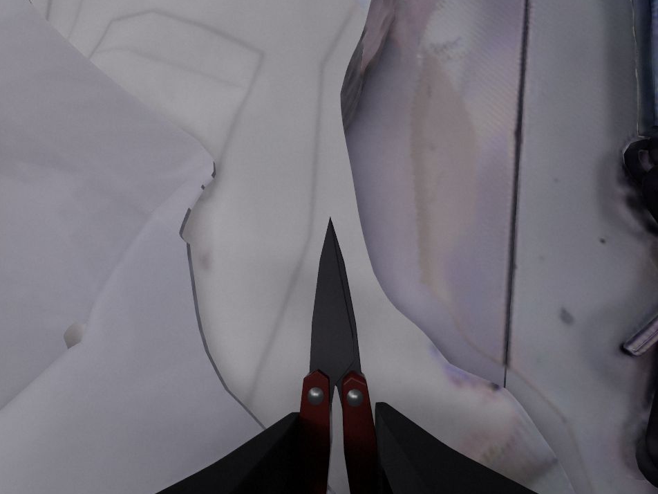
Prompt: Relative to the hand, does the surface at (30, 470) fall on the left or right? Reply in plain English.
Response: To center on the surface at (30, 470), the arm must translate left.

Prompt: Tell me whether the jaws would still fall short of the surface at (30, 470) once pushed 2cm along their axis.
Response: yes

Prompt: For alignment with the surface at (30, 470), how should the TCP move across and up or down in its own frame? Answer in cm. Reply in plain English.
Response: The sideways and vertical offset from the gripper's axis to the surface at (30, 470) is 12.6cm left and 4.1cm down.

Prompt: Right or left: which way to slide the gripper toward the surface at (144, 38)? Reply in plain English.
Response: To reach the surface at (144, 38), the hand has to go left.

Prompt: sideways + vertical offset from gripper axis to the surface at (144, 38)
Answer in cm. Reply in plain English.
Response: The in-plane displacement from the gripper axis to the surface at (144, 38) amounts to 12.9cm left and 18.2cm up.

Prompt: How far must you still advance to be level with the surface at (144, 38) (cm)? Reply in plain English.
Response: The forward offset of the surface at (144, 38) from the gripper's fingertips along the gripper's axis is 11.0cm.

